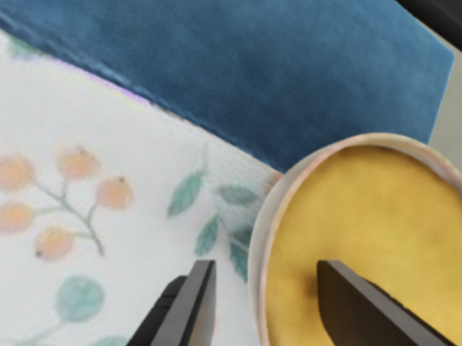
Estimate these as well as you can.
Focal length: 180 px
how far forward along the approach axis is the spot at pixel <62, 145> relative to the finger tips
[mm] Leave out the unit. 25
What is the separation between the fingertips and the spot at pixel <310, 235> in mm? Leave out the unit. 28
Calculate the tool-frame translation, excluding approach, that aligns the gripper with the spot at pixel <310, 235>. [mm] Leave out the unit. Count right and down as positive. 19, -16
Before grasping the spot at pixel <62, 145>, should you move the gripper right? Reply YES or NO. NO
